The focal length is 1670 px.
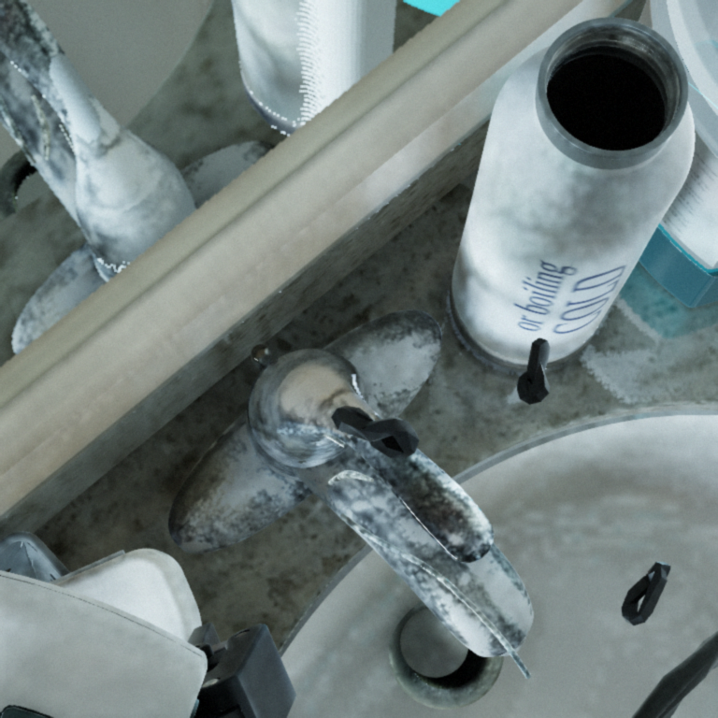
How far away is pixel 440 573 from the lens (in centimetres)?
69.0

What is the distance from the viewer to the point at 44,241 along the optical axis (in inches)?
20.95

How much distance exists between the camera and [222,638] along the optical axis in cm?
76.0

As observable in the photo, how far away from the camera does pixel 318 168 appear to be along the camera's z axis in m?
0.66

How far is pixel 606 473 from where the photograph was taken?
2.909 feet

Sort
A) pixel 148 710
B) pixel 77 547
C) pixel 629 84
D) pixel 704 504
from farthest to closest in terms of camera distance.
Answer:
pixel 704 504
pixel 77 547
pixel 629 84
pixel 148 710

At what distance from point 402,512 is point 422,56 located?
0.619 ft

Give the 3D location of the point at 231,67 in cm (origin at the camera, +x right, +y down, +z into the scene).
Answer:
(-4.0, -9.2, 52.8)

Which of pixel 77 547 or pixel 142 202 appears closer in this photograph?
pixel 142 202

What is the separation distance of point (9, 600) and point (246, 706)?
0.12m

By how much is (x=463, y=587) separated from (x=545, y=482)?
0.20 meters

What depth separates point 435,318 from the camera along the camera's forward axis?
31.42 inches

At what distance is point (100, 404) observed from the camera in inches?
25.92

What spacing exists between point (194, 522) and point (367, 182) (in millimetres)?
185

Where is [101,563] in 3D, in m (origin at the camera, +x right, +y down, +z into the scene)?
(-0.106, 0.084, 0.687)

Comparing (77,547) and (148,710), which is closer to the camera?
(148,710)

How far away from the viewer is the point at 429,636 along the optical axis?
0.90m
